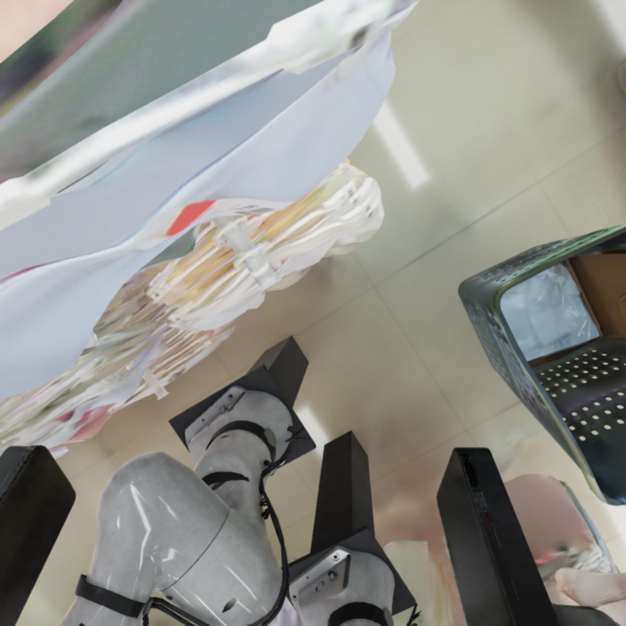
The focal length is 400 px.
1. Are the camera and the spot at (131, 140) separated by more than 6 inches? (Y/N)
N
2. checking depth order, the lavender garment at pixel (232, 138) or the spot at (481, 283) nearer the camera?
The lavender garment at pixel (232, 138)
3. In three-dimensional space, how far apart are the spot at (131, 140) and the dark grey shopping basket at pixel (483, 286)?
About 39.0 inches
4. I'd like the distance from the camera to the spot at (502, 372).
About 45.6 inches
